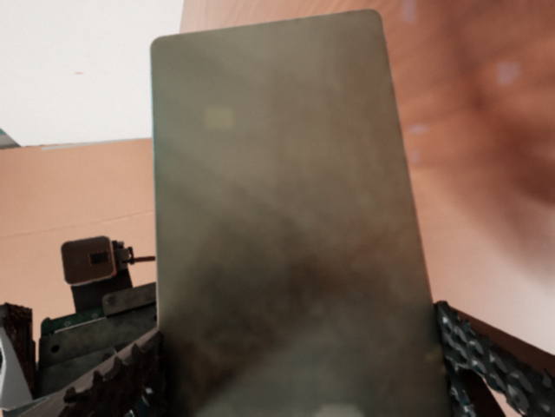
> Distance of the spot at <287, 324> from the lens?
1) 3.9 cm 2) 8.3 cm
2) 8.3 cm
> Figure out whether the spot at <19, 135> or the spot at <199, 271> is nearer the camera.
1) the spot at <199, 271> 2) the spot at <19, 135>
1) the spot at <199, 271>
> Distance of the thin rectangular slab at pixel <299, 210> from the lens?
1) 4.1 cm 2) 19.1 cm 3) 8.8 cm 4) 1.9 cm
3) 8.8 cm
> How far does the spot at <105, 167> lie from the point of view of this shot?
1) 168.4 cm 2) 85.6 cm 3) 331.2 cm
2) 85.6 cm
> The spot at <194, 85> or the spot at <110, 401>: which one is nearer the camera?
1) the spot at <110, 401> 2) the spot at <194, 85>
1) the spot at <110, 401>
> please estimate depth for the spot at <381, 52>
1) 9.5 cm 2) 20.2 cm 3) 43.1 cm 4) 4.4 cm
1) 9.5 cm
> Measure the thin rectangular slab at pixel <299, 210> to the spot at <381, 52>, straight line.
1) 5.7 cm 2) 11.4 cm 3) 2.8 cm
1) 5.7 cm
